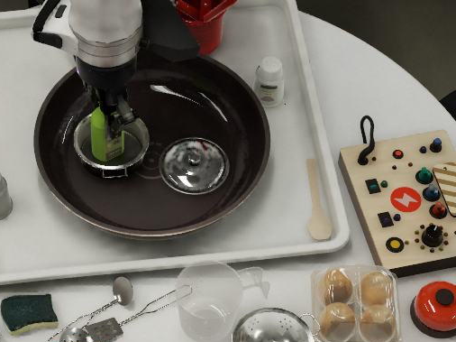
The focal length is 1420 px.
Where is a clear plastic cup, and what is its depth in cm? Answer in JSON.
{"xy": [206, 303], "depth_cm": 179.7}
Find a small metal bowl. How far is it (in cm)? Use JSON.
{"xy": [266, 331], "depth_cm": 176.1}
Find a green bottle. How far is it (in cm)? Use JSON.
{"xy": [102, 146], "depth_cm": 187.7}
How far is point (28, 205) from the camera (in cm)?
188.0
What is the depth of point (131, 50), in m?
1.691
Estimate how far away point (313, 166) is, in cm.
190.6
